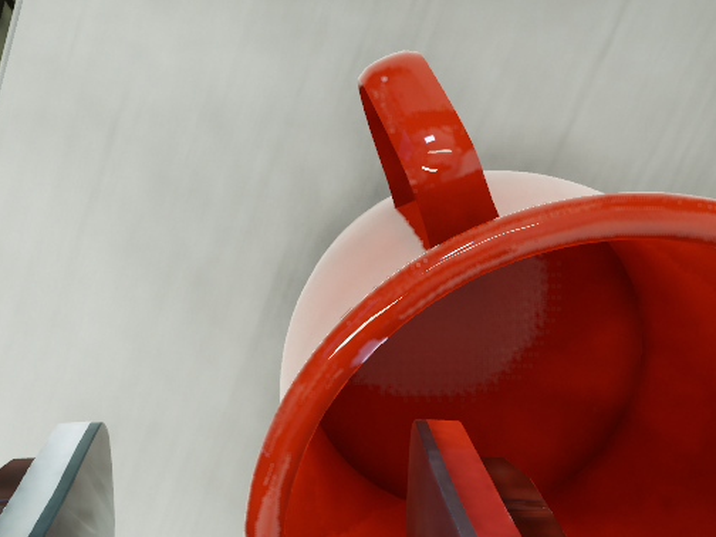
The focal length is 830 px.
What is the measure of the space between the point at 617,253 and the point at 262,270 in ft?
0.242

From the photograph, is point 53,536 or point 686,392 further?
point 686,392

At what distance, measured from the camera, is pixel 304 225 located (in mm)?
174

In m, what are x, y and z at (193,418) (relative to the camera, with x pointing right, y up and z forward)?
(-0.037, -0.033, 0.182)

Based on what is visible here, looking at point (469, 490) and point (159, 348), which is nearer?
point (469, 490)

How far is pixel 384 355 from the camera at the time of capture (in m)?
0.178

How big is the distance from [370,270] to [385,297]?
0.097 ft

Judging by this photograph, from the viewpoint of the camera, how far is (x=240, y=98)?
0.549 feet

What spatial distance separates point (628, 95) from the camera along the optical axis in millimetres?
174

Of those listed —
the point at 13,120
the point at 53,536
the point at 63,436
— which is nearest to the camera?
the point at 53,536

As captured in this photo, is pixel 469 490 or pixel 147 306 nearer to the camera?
pixel 469 490

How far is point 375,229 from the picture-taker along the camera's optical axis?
0.141 m

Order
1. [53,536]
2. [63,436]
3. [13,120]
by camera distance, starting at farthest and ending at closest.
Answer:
[13,120] > [63,436] > [53,536]

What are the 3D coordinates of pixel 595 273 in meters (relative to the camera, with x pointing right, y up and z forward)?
(0.049, -0.001, 0.178)

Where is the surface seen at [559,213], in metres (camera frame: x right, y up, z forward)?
(0.022, 0.006, 0.095)

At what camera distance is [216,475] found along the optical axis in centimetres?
18.6

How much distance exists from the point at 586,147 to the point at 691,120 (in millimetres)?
21

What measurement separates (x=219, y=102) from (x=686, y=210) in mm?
100

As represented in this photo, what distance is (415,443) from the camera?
0.114 meters

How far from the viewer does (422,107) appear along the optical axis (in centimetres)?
10.7

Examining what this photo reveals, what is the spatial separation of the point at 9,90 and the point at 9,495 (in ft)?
0.311

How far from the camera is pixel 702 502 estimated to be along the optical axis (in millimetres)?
153

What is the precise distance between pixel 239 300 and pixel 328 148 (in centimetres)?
3.7
